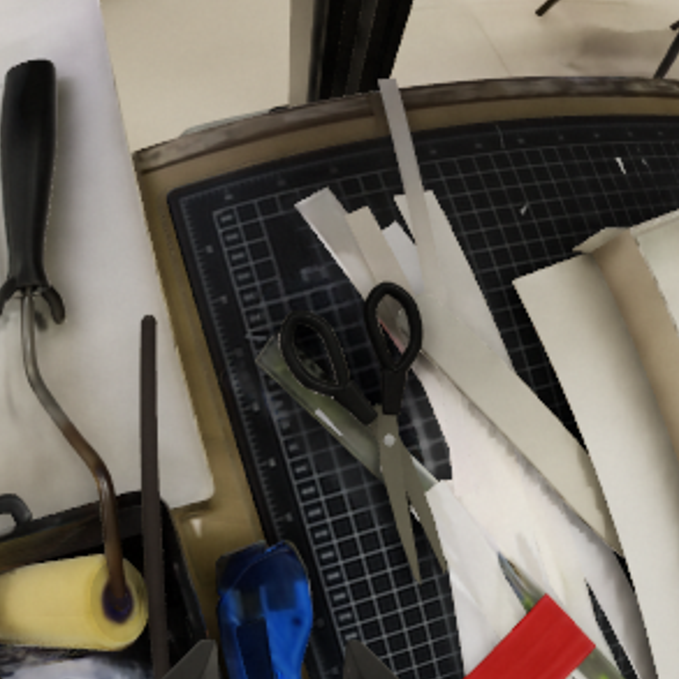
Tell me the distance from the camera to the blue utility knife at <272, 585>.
~8.5 inches.
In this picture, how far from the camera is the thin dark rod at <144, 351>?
~6.4 inches.
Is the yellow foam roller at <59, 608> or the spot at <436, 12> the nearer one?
The yellow foam roller at <59, 608>.
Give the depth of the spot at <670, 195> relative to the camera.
~11.4 inches.
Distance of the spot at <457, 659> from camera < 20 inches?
Yes.
